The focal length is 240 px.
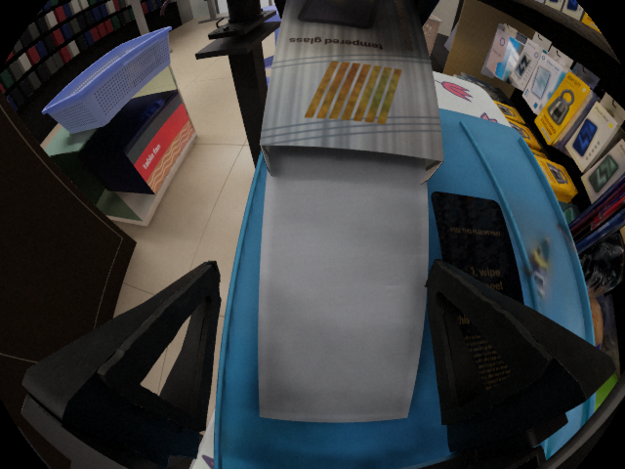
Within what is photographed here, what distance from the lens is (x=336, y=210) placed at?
107 mm

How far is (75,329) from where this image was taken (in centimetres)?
38.1

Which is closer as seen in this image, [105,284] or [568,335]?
[568,335]

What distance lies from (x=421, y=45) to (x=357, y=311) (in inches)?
5.63

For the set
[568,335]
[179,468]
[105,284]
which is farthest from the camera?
[105,284]

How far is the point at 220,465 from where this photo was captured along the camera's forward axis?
0.272 feet

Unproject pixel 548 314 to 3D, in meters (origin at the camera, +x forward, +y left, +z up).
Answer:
(0.117, -0.182, -0.061)

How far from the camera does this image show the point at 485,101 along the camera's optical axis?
0.256 metres

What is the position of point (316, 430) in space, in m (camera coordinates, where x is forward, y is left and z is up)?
(0.096, -0.002, -0.100)

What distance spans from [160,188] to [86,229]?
32.9 centimetres

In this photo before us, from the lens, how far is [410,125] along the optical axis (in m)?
0.095

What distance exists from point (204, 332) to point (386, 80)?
13.4cm

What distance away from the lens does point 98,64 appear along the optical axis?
418 mm

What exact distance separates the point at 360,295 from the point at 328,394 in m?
0.051

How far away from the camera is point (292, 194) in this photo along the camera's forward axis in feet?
0.354

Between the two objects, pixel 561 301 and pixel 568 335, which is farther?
pixel 561 301

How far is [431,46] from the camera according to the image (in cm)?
76.5
